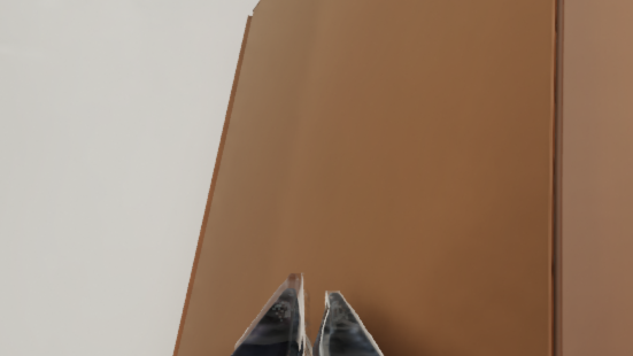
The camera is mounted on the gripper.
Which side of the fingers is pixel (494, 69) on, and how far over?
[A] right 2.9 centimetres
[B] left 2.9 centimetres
[A]
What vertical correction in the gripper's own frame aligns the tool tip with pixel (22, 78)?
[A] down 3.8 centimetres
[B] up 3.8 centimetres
[A]
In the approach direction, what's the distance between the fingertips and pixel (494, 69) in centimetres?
1.4 centimetres
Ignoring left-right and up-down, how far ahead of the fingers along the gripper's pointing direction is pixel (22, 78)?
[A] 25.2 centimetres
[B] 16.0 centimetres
[A]
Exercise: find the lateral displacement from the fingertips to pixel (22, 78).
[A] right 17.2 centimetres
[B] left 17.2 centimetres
[B]
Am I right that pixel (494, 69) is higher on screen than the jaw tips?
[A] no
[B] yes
[B]
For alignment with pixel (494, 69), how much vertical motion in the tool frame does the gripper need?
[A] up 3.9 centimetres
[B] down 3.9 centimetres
[A]
